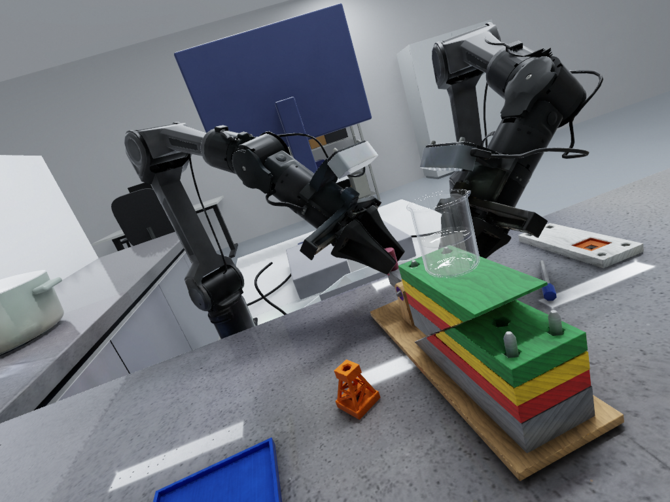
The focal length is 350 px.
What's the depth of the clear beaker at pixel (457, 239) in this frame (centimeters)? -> Roughly 26.0 centimetres.
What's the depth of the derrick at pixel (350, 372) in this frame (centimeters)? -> Roughly 30.7 centimetres.
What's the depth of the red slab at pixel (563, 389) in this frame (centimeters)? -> Roughly 22.4 centimetres.
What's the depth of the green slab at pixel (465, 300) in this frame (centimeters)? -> Roughly 24.1 centimetres.
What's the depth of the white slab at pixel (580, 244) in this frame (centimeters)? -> Roughly 46.3 centimetres.
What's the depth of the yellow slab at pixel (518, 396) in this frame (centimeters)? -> Roughly 21.4 centimetres.
